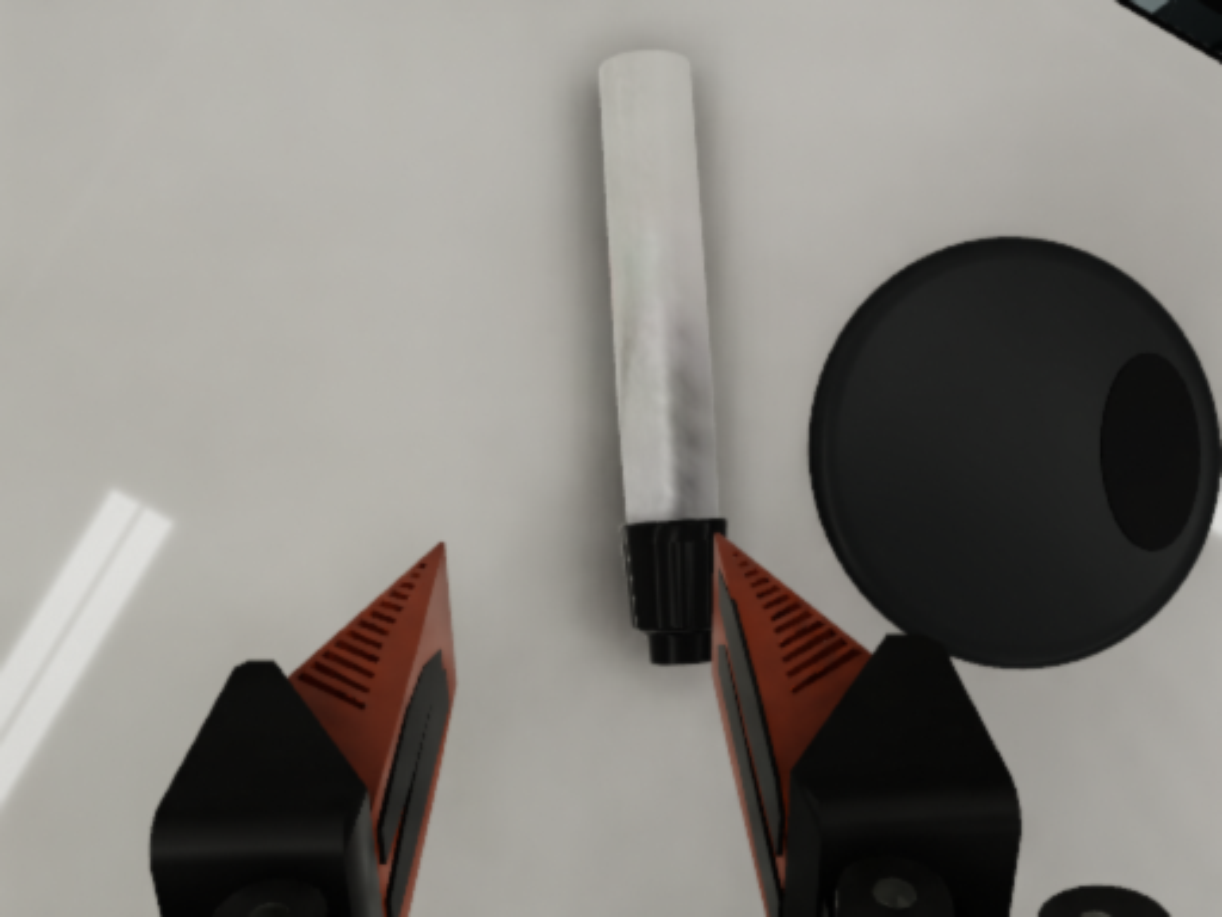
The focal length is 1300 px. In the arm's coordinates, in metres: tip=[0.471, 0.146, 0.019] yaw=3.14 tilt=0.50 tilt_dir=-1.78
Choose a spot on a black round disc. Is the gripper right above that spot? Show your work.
Black round disc: pixel (958, 538)
Where the gripper would land: (548, 601)
Error right in the picture: about 0.084 m
Error up in the picture: about 0.010 m
Picture right, in the arm's axes = (cos(yaw), sin(yaw)) = (cos(3.14), sin(3.14)) = (-1.000, 0.002)
Picture up, in the arm's axes = (-sin(yaw), cos(yaw)) = (-0.002, -1.000)
Move = error right * picture right + error up * picture up = 0.084 * (-1.000, 0.002) + 0.010 * (-0.002, -1.000) = (-0.084, -0.010) m
Target = tip + move = (0.471, 0.146) + (-0.084, -0.010) = (0.387, 0.136) m
Length of the move = sqrt((-0.084)^2 + (-0.010)^2) = 0.085 m
Lined up (within 0.02 m)? 0.085 >= 0.02, so no
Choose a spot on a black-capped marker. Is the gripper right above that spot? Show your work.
Black-capped marker: pixel (657, 146)
Where the gripper would land: (548, 601)
Error right in the picture: about 0.022 m
Error up in the picture: about 0.086 m
Picture right, in the arm's axes = (cos(yaw), sin(yaw)) = (cos(3.14), sin(3.14)) = (-1.000, 0.002)
Picture up, in the arm's axes = (-sin(yaw), cos(yaw)) = (-0.002, -1.000)
Move = error right * picture right + error up * picture up = 0.022 * (-1.000, 0.002) + 0.086 * (-0.002, -1.000) = (-0.022, -0.086) m
Target = tip + move = (0.471, 0.146) + (-0.022, -0.086) = (0.449, 0.060) m
Length of the move = sqrt((-0.022)^2 + (-0.086)^2) = 0.089 m
Lined up (within 0.02 m)? 0.089 >= 0.02, so no
